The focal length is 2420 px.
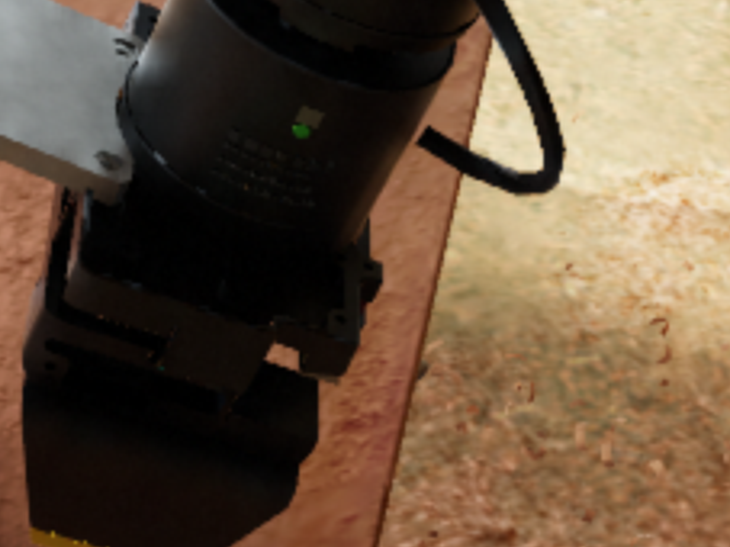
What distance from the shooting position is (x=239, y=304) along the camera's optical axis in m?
0.484

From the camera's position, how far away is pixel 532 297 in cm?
181.8

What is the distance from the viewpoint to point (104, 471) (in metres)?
0.498

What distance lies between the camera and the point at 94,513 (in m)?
0.506

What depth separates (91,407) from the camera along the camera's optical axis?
1.619ft

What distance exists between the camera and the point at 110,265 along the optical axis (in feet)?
1.563

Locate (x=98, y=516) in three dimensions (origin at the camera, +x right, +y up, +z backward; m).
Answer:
(-0.056, -0.051, -0.507)

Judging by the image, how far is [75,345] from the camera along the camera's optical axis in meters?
0.482

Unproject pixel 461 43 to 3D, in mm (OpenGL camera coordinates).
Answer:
(32, 75, -798)

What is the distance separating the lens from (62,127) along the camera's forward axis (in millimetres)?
490

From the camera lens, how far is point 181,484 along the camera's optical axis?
0.500m
